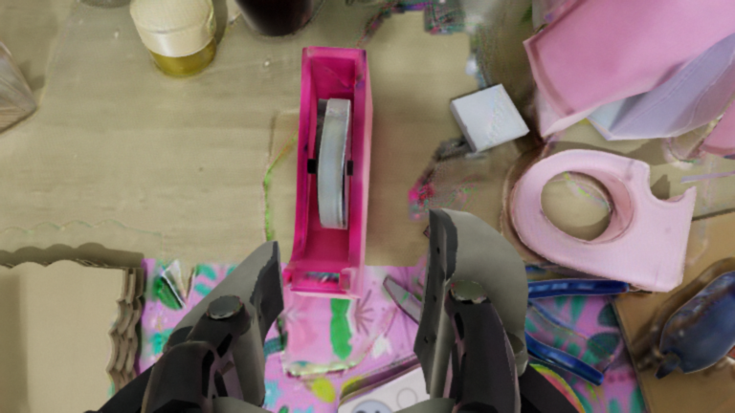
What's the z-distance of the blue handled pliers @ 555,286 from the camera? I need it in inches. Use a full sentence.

In camera coordinates, the blue handled pliers @ 555,286 has a depth of 10.5 in.

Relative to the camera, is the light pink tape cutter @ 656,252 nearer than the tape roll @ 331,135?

no

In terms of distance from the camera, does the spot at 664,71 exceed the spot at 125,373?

no

